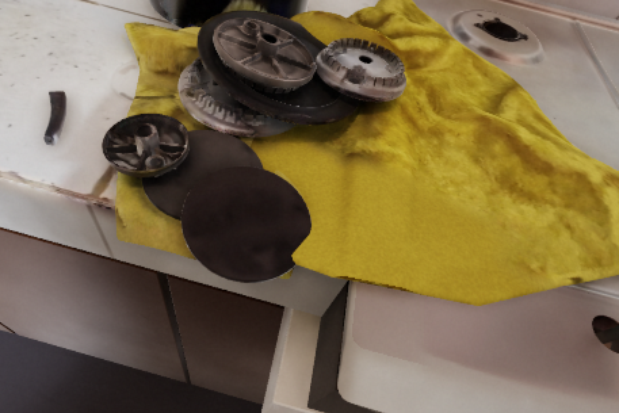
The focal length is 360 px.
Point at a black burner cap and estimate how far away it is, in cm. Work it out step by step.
Pixel: (258, 243)
Edge pixels: (185, 198), (297, 246)
Size in pixels = √((297 − 185)² + (246 − 198)²) = 122 px
True size ≈ 6.9 cm
Depth = focal length × true size ÷ size in pixels = 360 × 6.9 ÷ 122 = 20.4 cm
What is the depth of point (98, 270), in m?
0.410
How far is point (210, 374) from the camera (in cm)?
72.1
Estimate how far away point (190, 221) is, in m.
0.195
